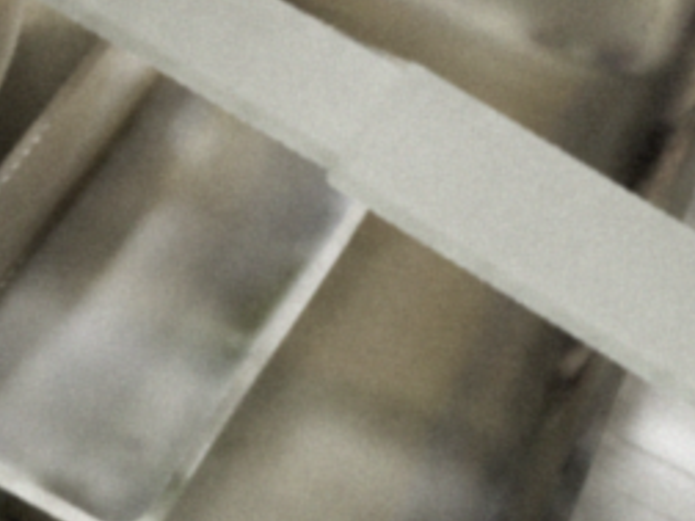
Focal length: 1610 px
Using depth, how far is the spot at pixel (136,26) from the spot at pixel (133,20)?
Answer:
0.1 centimeters
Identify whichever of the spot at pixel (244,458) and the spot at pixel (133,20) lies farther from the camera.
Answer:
the spot at pixel (244,458)
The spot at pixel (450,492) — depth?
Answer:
31.8 centimeters
